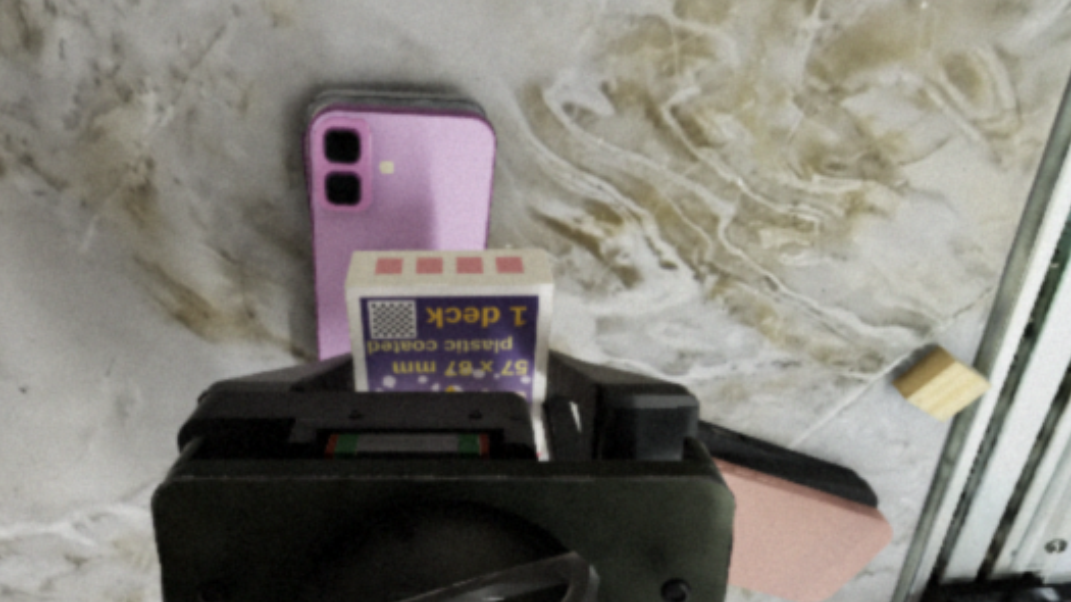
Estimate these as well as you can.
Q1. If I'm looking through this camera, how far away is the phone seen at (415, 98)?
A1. Close to 24.4cm.

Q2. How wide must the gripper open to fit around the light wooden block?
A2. Close to 3.2cm.

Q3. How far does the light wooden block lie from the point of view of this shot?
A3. The depth is 32.1cm.

